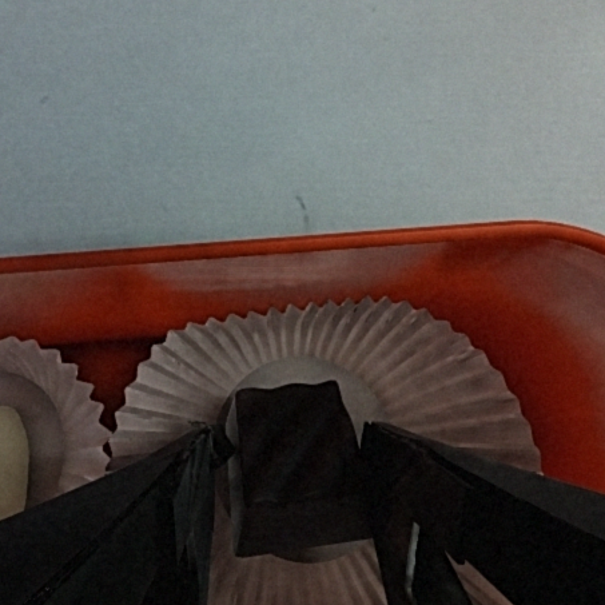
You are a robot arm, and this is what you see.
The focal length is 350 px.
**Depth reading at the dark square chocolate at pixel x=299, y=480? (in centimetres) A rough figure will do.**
6 centimeters

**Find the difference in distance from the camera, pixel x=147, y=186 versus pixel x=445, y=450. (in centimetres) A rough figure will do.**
6 centimeters

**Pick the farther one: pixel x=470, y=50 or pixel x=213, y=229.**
pixel x=470, y=50

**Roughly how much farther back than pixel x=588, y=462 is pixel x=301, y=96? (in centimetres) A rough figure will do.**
6 centimeters

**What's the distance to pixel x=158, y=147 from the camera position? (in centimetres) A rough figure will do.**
12 centimeters

